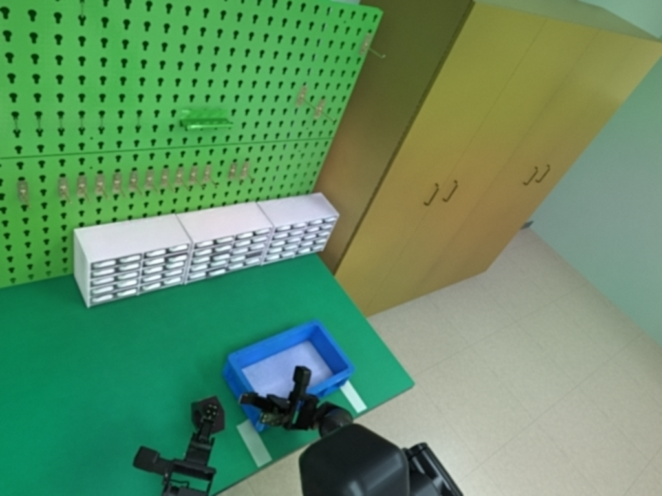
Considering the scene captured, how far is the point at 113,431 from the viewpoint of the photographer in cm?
132.9

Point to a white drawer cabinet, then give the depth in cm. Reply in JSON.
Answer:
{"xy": [141, 243], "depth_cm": 155.2}

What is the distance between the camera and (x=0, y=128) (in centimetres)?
117.1

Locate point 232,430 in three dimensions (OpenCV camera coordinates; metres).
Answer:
(-0.299, 0.553, 1.445)

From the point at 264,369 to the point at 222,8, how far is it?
3.653ft

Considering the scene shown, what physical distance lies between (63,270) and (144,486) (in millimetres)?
795

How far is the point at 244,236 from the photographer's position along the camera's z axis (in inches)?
69.44

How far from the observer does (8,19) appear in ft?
3.354

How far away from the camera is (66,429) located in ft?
4.238

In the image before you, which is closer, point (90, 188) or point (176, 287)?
point (90, 188)

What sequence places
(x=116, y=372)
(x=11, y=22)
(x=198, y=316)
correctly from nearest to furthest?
(x=11, y=22), (x=116, y=372), (x=198, y=316)

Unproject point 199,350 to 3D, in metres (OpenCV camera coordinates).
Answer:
(-0.441, 0.344, 1.600)

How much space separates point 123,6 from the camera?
44.56 inches

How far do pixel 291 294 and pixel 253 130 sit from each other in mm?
664

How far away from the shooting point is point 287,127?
1723mm

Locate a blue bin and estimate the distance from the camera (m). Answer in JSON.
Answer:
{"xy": [319, 340], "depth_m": 1.732}

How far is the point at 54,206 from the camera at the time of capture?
1412mm

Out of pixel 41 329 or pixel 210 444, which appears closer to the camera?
pixel 210 444

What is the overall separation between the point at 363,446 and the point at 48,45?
111.0cm
